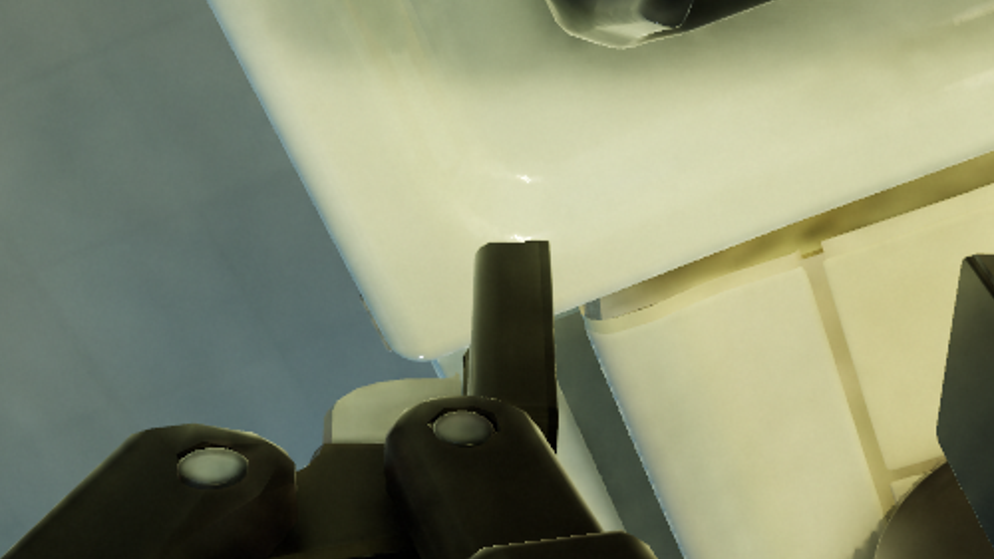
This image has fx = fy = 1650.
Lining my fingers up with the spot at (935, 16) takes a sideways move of 0.048 meters to the right.
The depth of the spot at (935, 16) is 0.274 meters.
